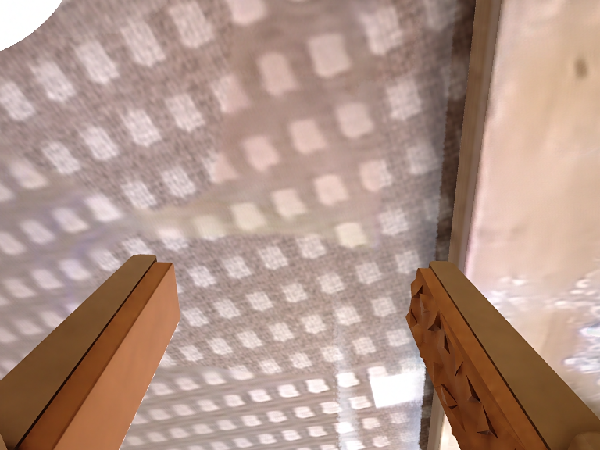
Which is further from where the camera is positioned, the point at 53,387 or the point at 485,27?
the point at 485,27

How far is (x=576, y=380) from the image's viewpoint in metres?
0.18

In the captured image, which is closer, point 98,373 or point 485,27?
point 98,373

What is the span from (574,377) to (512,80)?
0.16 metres

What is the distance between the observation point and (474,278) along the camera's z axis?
149 millimetres

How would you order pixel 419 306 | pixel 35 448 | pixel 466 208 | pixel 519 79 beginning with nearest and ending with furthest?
1. pixel 35 448
2. pixel 419 306
3. pixel 519 79
4. pixel 466 208

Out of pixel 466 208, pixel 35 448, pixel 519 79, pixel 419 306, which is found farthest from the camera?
pixel 466 208

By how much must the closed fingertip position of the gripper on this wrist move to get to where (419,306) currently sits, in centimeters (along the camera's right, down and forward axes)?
(2.2, 0.2, -0.4)

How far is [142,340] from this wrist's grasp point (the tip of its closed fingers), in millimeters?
26

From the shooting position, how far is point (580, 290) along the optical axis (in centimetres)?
15.0

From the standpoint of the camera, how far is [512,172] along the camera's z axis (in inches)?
4.87

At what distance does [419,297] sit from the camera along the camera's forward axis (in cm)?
6.1

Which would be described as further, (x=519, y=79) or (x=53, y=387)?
(x=519, y=79)

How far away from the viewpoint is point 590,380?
181 mm

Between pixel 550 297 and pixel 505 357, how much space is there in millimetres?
137

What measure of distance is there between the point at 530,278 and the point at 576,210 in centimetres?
3.2

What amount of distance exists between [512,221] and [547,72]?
0.169 ft

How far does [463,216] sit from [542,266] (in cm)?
3.7

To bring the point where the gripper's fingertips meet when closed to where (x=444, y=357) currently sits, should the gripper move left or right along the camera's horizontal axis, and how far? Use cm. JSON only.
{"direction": "right", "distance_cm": 2.1}

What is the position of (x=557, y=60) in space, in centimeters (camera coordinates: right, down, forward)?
(7.4, -4.7, 10.5)

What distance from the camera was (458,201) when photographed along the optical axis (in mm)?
147

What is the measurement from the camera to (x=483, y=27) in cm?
11.1

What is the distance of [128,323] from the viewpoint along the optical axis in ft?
0.16

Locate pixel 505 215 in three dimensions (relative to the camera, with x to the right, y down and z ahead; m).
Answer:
(0.075, -0.004, 0.133)

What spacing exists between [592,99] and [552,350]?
0.12m

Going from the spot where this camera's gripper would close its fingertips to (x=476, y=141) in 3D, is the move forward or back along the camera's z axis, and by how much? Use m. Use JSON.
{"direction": "forward", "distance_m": 0.058}

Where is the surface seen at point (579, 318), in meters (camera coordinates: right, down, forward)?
(0.121, 0.040, 0.159)
